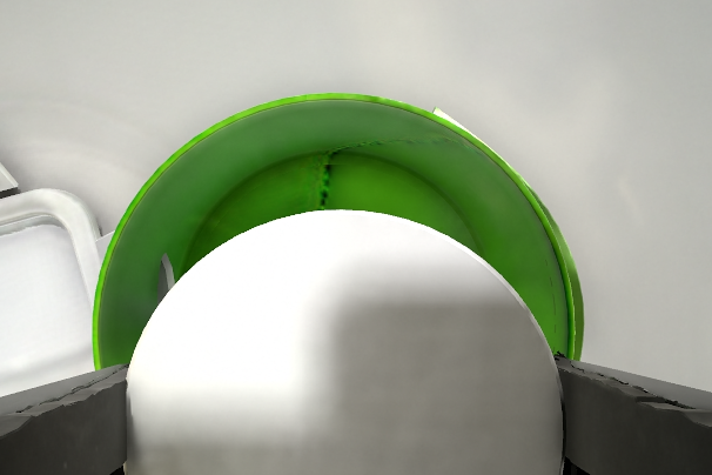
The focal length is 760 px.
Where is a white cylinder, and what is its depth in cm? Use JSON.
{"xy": [257, 463], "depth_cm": 8.3}
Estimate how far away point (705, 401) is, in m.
0.06
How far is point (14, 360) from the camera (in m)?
0.20
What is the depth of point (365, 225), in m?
0.08
